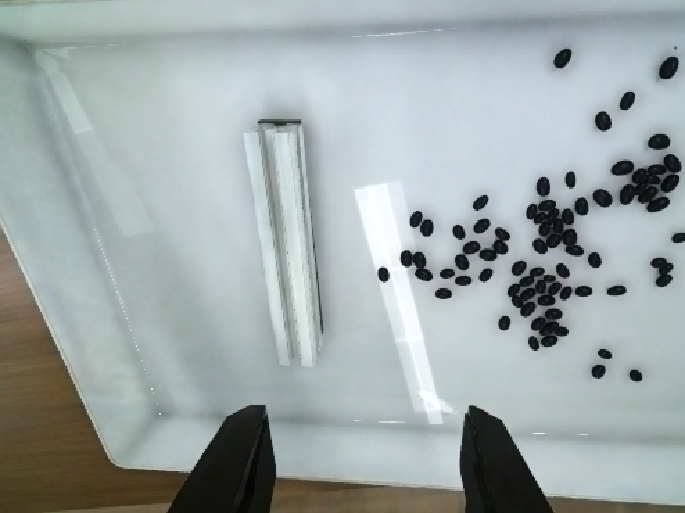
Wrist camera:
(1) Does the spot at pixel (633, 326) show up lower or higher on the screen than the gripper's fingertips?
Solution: higher
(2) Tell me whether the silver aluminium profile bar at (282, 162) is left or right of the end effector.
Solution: left
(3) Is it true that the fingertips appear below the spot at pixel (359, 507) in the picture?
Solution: no
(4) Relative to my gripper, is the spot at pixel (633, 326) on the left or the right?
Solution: right
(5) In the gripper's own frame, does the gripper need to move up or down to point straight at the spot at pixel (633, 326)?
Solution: down
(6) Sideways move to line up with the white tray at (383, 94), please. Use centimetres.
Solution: right by 0.4 cm
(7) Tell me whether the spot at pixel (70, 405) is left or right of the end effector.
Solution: left
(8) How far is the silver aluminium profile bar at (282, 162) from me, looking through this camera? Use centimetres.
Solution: 17.6 cm
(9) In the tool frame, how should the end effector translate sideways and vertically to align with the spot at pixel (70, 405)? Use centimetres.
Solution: left by 21.5 cm; down by 12.9 cm
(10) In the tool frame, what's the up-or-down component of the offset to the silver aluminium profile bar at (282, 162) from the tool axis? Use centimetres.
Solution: up by 5.8 cm
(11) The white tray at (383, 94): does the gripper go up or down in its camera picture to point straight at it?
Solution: up
